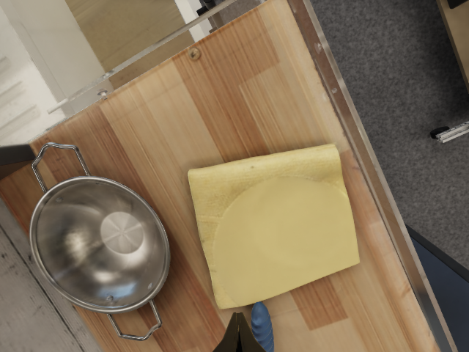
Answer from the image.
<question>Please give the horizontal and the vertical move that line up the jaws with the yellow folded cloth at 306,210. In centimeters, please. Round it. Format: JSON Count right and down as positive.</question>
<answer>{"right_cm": 5, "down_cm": -6}</answer>
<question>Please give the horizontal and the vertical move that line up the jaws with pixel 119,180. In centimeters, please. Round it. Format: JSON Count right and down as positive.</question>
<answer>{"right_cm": -9, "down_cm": -8}</answer>
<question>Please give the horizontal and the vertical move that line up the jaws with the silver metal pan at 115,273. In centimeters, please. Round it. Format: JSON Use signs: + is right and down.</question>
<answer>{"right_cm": -9, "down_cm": -1}</answer>
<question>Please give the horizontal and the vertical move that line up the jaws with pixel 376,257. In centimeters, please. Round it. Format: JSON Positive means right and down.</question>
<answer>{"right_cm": 10, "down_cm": -3}</answer>
